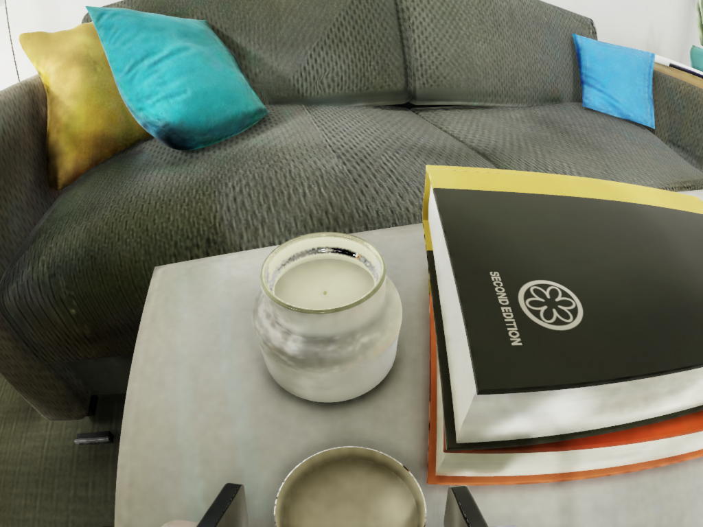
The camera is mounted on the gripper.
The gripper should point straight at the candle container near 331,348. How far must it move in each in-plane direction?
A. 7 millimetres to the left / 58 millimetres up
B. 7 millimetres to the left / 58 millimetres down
A.
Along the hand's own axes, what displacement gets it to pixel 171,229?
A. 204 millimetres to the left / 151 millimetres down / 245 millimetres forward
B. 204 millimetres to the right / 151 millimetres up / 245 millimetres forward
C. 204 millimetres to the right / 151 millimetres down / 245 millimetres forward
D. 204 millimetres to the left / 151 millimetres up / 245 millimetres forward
D.
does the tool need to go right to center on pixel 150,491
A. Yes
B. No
B.
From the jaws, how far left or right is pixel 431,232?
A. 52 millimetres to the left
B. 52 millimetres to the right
B.
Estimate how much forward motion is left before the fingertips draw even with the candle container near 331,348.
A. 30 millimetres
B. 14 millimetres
A.
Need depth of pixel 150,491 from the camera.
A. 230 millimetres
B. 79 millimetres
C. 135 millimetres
C.
